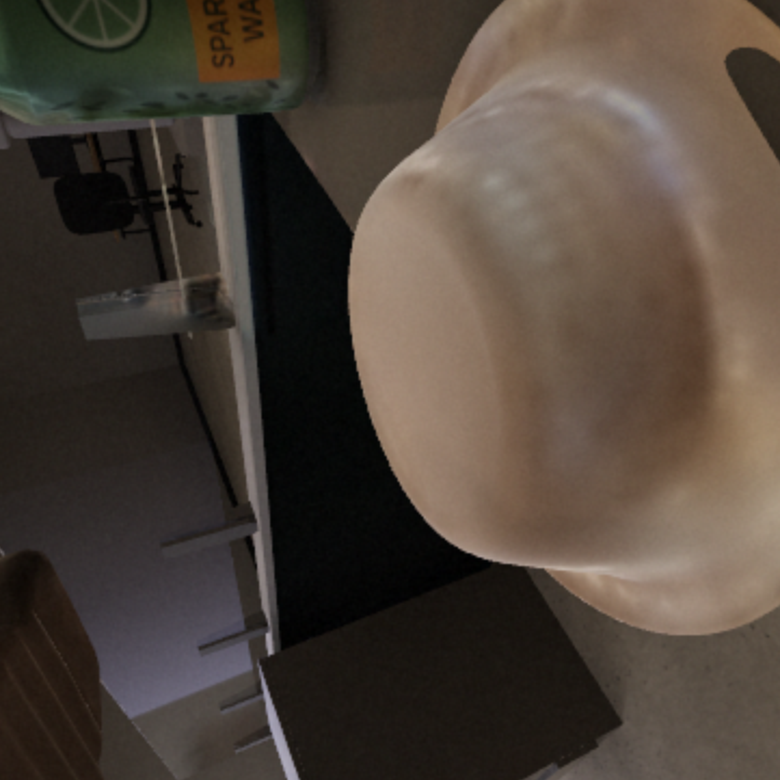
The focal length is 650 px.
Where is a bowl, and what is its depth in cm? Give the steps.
Position in the image: (541, 353)
Edge pixels: (518, 563), (765, 15)
Span in the image = √((765 - 518)² + (563 - 15)²) = 601 px
Physical span ≈ 10.1 cm
Distance = focal length × physical span / span in the image = 650 × 10.1 / 601 = 10.9 cm
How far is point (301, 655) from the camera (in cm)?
185.5
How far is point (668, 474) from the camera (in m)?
0.115
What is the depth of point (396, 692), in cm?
182.6
